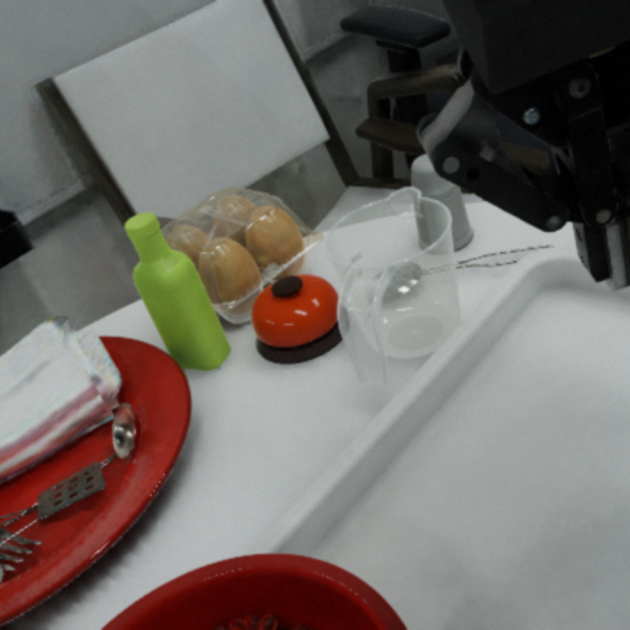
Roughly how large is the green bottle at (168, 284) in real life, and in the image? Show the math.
True span ≈ 12.2 cm
Endpoints: (134, 215), (212, 370)
Span in pixels = √((212 − 134)² + (370 − 215)²) = 174 px
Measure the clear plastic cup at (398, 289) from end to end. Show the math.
True span ≈ 10.8 cm
Endpoints: (381, 199), (411, 357)
Span in pixels = √((411 − 381)² + (357 − 199)²) = 161 px
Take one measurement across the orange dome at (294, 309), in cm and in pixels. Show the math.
True span ≈ 6.2 cm
Endpoints: (289, 275), (303, 361)
Span in pixels = √((303 − 289)² + (361 − 275)²) = 87 px
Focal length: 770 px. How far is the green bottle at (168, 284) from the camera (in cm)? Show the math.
Distance from the camera = focal length × true span ÷ span in pixels = 770 × 12.2 ÷ 174 = 54.0 cm
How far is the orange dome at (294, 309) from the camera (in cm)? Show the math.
Distance from the camera = focal length × true span ÷ span in pixels = 770 × 6.2 ÷ 87 = 54.9 cm
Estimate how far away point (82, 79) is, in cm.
122.1
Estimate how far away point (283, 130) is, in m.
1.441
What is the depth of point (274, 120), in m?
1.431
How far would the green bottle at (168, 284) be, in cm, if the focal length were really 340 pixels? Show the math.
Distance from the camera = focal length × true span ÷ span in pixels = 340 × 12.2 ÷ 174 = 23.8 cm
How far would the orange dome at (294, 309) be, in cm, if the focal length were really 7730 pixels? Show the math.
Distance from the camera = focal length × true span ÷ span in pixels = 7730 × 6.2 ÷ 87 = 550.9 cm
